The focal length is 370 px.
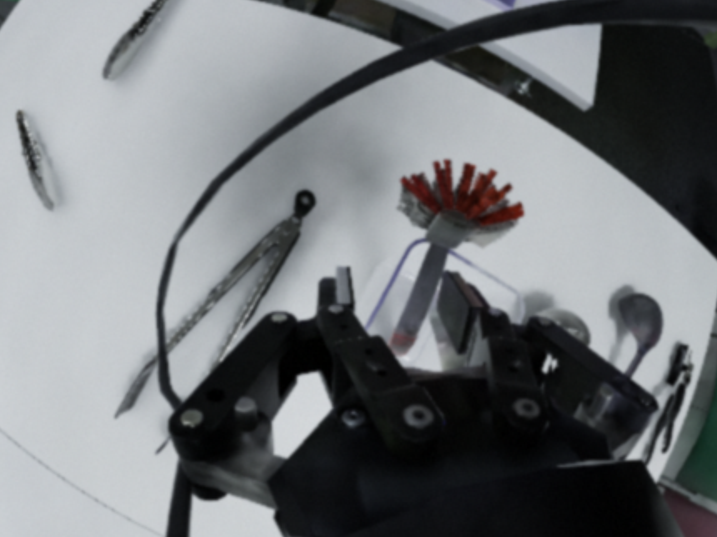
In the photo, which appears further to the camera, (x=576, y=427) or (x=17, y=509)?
(x=17, y=509)

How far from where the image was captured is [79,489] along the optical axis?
0.361m

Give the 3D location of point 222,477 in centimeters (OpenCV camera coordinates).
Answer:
(-3.0, 4.7, 7.0)

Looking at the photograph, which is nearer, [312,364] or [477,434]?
[477,434]

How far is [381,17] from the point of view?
0.733m

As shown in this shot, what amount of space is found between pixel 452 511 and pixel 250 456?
0.052m

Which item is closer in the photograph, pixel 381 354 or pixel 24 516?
pixel 381 354

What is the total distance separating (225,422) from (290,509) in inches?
1.01

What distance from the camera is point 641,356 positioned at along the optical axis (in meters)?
0.402

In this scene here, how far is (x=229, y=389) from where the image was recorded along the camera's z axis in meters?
0.083

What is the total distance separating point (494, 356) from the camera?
9.5 centimetres

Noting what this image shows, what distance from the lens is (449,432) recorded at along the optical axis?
0.078m

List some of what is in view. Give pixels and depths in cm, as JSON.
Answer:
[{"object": "black kitchen utensil", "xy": [679, 364], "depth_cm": 44.6}, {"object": "black ladle", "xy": [649, 326], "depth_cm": 39.4}]

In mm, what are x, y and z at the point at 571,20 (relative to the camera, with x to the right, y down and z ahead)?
(27, -31, 34)

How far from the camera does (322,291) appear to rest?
147mm

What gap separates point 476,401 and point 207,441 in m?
0.065

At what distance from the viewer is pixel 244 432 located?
80 mm

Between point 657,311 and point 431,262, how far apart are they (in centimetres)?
39.7
